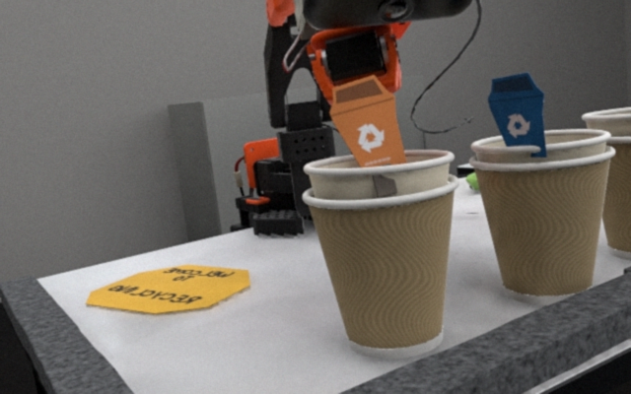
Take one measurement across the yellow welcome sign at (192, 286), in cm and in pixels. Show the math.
Real size ≈ 12.7 cm
Edges: (87, 299), (249, 279)
Size in pixels = sqrt((249 - 87)^2 + (299 - 279)^2) = 163 px
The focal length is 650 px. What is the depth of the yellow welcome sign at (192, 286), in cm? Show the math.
Depth = focal length * real size / size in pixels = 650 * 12.7 / 163 = 50.6 cm
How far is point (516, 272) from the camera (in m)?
0.39
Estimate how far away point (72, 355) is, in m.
0.35
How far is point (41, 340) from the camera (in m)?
0.38
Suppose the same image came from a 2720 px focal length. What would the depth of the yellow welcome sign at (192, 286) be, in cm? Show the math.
Depth = focal length * real size / size in pixels = 2720 * 12.7 / 163 = 211.9 cm
